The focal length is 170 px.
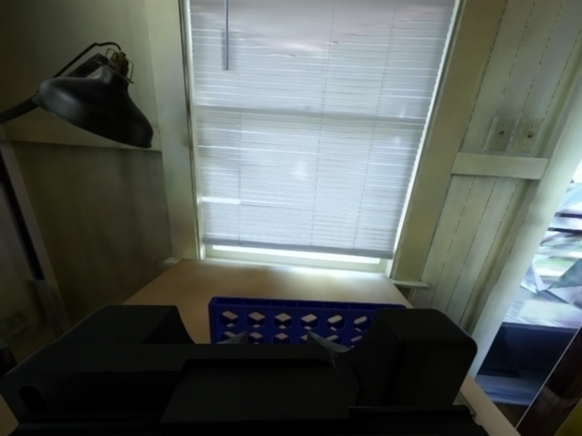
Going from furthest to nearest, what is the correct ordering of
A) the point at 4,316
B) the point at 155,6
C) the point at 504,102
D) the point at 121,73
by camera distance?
the point at 4,316 → the point at 504,102 → the point at 155,6 → the point at 121,73

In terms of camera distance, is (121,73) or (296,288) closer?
(121,73)

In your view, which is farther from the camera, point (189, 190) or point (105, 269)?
point (105, 269)

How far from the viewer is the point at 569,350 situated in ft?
2.11

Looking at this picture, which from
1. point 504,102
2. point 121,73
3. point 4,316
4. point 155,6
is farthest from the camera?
point 4,316

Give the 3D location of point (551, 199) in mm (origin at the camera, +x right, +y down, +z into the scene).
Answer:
(1008, -72, 674)

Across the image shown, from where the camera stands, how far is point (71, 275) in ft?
2.93

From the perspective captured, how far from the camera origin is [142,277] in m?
0.88

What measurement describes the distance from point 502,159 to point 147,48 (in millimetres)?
1350

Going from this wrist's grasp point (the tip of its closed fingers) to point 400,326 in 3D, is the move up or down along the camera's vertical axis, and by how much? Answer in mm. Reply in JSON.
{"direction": "up", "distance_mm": 68}

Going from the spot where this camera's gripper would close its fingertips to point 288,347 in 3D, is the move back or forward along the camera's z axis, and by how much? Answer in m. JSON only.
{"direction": "back", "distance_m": 0.103}

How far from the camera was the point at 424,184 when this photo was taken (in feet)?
2.23

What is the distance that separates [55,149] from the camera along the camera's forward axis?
2.387ft

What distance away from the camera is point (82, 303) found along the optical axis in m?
0.94

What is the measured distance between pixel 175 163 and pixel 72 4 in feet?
1.94

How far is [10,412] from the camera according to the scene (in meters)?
0.28

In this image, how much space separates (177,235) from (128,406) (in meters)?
0.89

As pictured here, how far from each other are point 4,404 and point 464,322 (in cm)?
146.7

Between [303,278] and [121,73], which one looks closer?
[121,73]

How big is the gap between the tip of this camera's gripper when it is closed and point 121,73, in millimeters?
658

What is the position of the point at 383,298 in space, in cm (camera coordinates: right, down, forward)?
(32.6, 28.4, 61.2)

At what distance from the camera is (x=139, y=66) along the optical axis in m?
0.64

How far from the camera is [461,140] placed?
63.5cm

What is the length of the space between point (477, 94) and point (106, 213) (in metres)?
1.56

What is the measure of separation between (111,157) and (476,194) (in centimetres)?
149.9

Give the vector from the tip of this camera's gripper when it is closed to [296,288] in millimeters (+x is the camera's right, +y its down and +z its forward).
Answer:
(31, 160, 495)

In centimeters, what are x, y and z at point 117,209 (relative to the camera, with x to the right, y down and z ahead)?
(-78.1, -3.9, 78.5)
